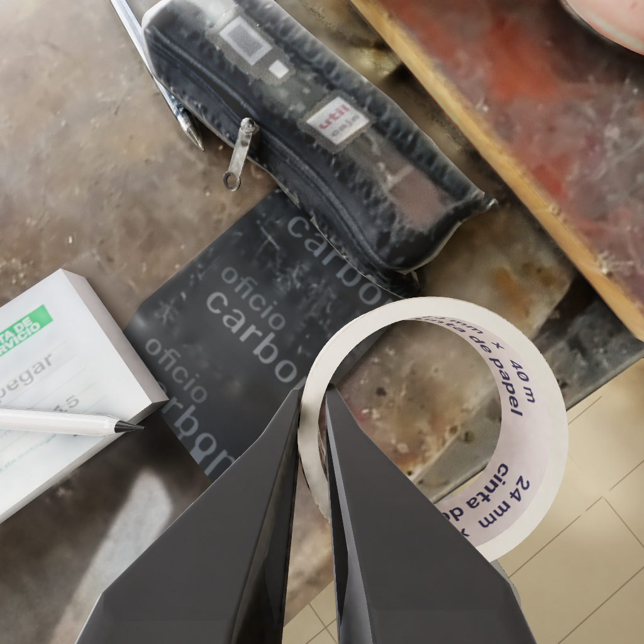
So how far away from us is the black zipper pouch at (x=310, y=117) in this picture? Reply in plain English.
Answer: The black zipper pouch at (x=310, y=117) is at a depth of 0.138 metres.
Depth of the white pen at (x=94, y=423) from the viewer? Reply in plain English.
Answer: The scene depth at the white pen at (x=94, y=423) is 0.135 metres.
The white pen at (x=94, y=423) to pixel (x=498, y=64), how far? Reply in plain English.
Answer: The vector from the white pen at (x=94, y=423) to pixel (x=498, y=64) has a length of 0.276 metres.
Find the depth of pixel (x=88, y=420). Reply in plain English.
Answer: In camera coordinates, pixel (x=88, y=420) has a depth of 0.135 metres.
